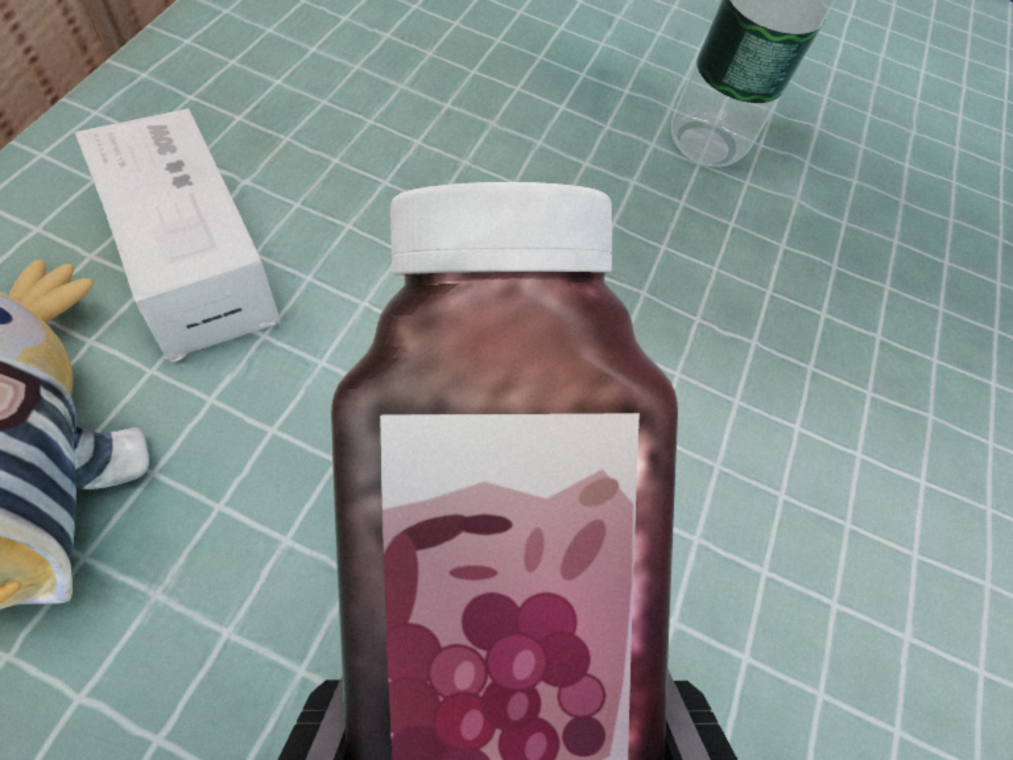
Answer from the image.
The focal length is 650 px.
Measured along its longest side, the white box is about 134 millimeters.
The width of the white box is 61 millimeters.
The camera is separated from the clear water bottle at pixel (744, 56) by 414 millimeters.
